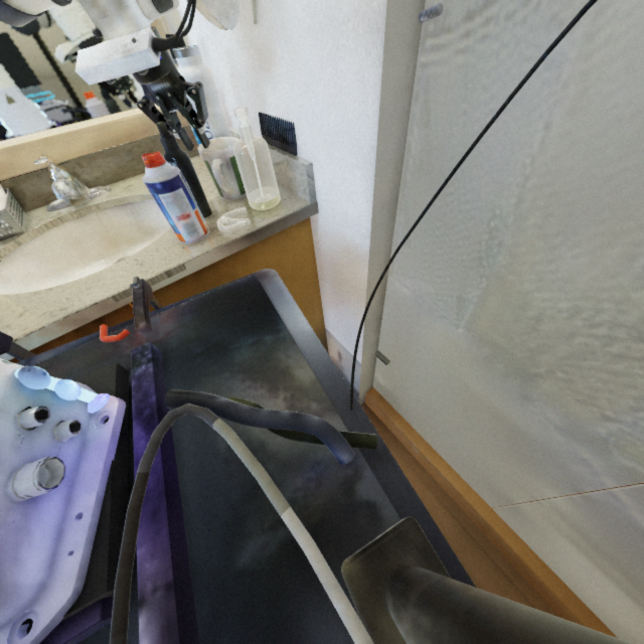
Q1. What's the distance from my viewpoint to the clear bottle at <261, 190> (centimetres)? Digits only.
A1. 55.5

Q2. What's the distance from my viewpoint to the spot at pixel <546, 601> (centimetres)? Digits only.
A2. 76.0

Q3. What's the distance from my viewpoint to the spot at pixel <504, 582> (centimetres)? Digits only.
A3. 80.4

Q4. What's the distance from my viewpoint to the black comb at <277, 133> (centimetres)? Digits only.
A4. 58.0

Q5. What's the distance from my viewpoint to the spot at pixel <25, 156> (centimetres)? Digits only.
A5. 65.1

Q6. What's the distance from my viewpoint to the spot at pixel <496, 532> (centimetres)? Digits only.
A6. 79.8

Q7. which of the spot at pixel <100, 518> and the spot at pixel <173, 373> does the camera see from farther away
A7. spot at pixel <173, 373>

